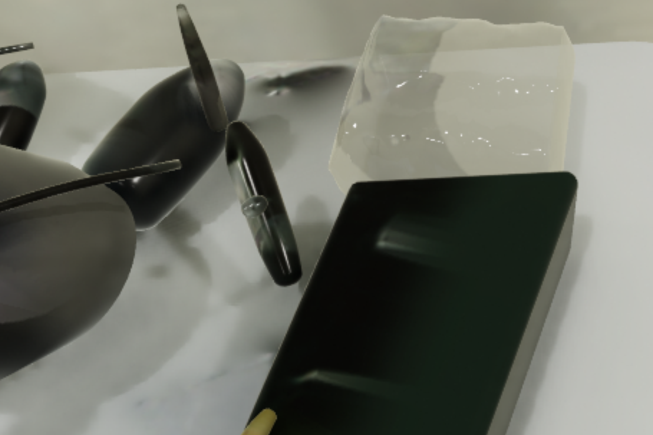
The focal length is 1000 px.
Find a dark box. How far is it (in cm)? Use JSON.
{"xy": [398, 429], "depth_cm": 22.5}
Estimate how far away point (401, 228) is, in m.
0.272
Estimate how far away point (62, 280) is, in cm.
23.5
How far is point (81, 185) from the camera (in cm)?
22.0
